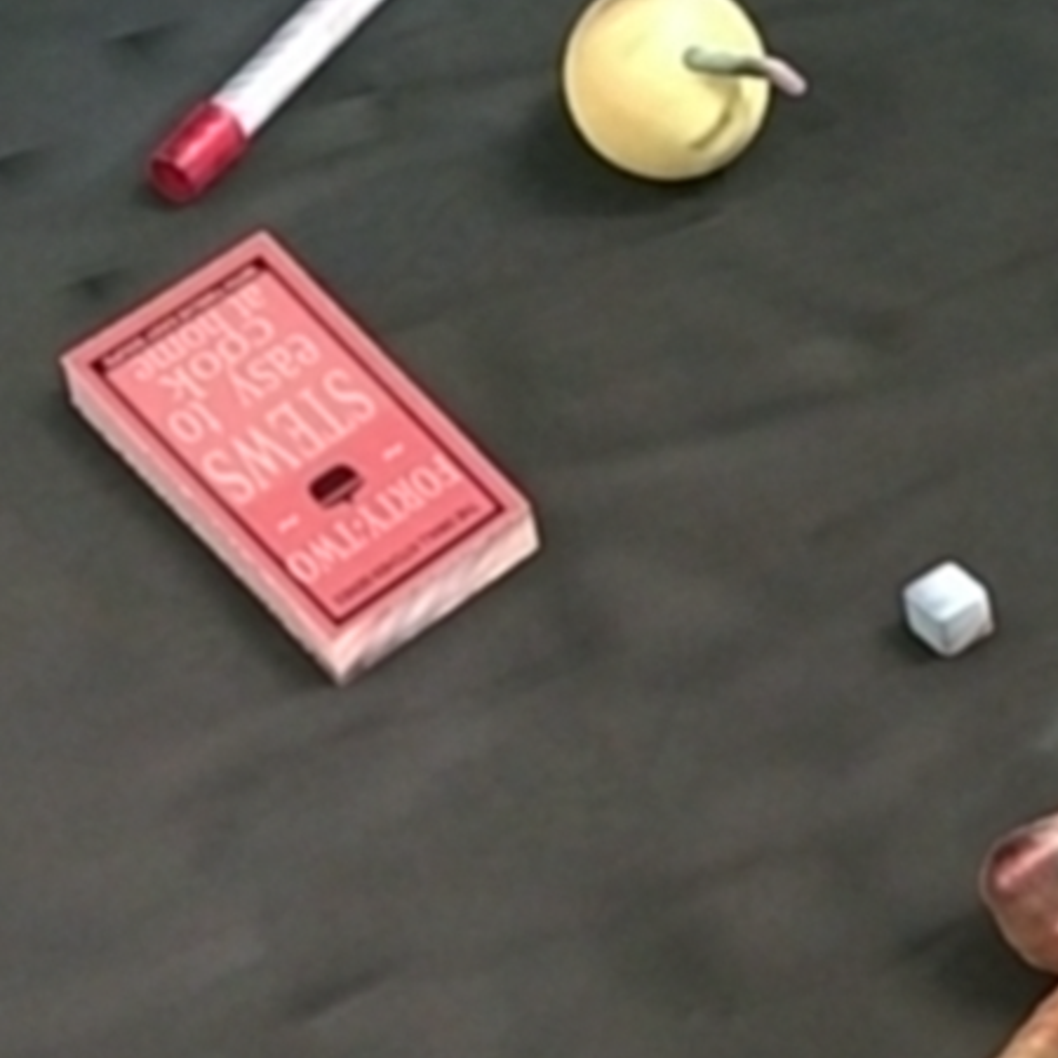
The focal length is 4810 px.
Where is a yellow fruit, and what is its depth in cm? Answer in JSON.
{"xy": [694, 64], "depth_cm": 152.8}
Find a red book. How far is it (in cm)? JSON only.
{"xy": [262, 414], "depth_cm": 150.4}
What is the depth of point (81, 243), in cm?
161.1
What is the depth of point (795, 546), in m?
1.439
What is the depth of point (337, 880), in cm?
137.9
